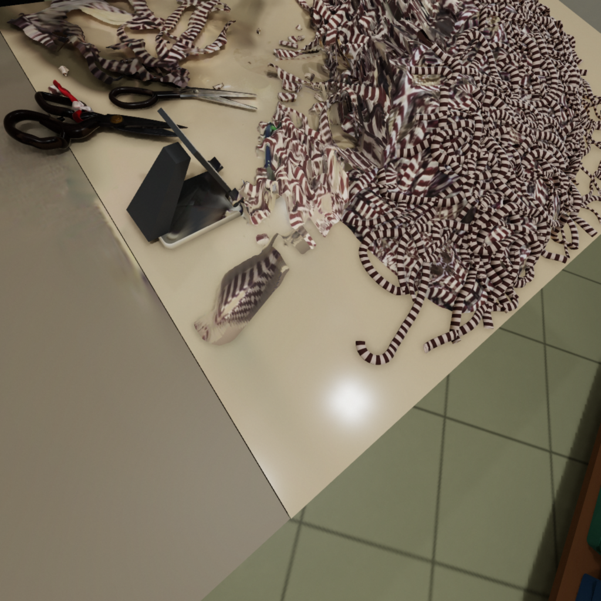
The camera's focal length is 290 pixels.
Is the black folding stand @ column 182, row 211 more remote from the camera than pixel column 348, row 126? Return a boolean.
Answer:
False
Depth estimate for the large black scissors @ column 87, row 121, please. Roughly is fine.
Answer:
Somewhere near 0.38 m.
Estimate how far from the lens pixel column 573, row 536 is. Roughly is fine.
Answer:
Roughly 0.92 m from the viewpoint.
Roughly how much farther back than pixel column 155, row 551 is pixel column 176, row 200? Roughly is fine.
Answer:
by 0.07 m
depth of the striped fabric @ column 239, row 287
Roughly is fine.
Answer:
Around 0.35 m.
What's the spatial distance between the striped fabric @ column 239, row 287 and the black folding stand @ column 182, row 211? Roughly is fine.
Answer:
Somewhere around 0.12 m.
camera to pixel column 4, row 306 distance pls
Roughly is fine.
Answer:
The depth is 0.31 m.
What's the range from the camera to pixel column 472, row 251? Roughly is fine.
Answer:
Looks like 0.41 m.
